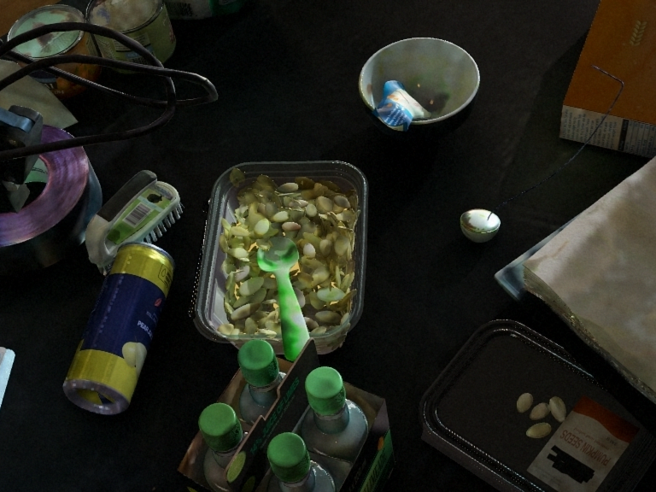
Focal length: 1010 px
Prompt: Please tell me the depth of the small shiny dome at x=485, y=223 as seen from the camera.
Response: ~90.1cm.

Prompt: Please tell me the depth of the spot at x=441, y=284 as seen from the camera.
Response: ~90.1cm.

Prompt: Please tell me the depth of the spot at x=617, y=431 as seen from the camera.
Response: ~79.5cm.

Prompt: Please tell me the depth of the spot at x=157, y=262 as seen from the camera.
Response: ~89.0cm.

